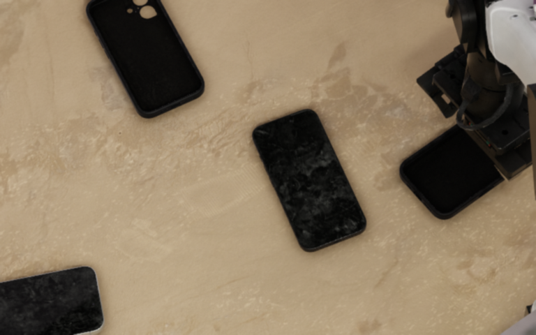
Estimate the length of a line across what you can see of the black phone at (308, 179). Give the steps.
True span ≈ 7.1 cm
Endpoints: (277, 194), (341, 165)
Apparent span = √((341 - 277)² + (194 - 165)²) = 70 px
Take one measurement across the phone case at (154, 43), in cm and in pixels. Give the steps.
True span ≈ 7.8 cm
Endpoints: (112, 66), (177, 31)
Apparent span = √((177 - 112)² + (66 - 31)²) = 74 px
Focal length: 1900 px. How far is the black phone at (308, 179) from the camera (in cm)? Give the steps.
Distance = focal length · true span / apparent span = 1900 · 7.1 / 70 = 192.7 cm
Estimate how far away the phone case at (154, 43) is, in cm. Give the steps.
Distance = focal length · true span / apparent span = 1900 · 7.8 / 74 = 200.3 cm
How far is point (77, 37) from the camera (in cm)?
198.4
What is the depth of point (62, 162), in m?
1.916
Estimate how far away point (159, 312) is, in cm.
184.1
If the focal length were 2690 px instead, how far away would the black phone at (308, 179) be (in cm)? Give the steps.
Distance = focal length · true span / apparent span = 2690 · 7.1 / 70 = 272.8 cm
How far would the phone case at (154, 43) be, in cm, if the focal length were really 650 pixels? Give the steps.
Distance = focal length · true span / apparent span = 650 · 7.8 / 74 = 68.5 cm
